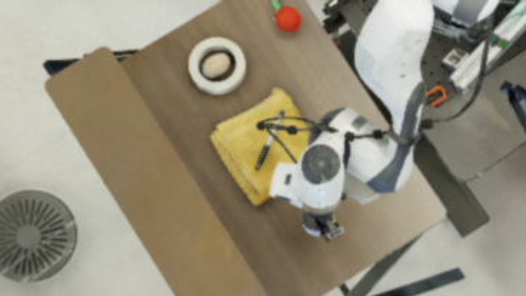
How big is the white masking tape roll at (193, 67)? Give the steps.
Real size ~ 11.9 cm
Edges: (217, 37), (217, 94)
Size in the image = 94 - 37 = 57 px
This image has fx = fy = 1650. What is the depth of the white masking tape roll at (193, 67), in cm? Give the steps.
Distance from the camera = focal length * real size / size in the image = 1650 * 11.9 / 57 = 344.5 cm
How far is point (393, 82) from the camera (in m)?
2.762
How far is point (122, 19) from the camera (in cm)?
411.8
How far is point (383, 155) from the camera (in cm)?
290.6
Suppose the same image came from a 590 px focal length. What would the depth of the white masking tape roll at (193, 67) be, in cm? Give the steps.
Distance from the camera = focal length * real size / size in the image = 590 * 11.9 / 57 = 123.2 cm
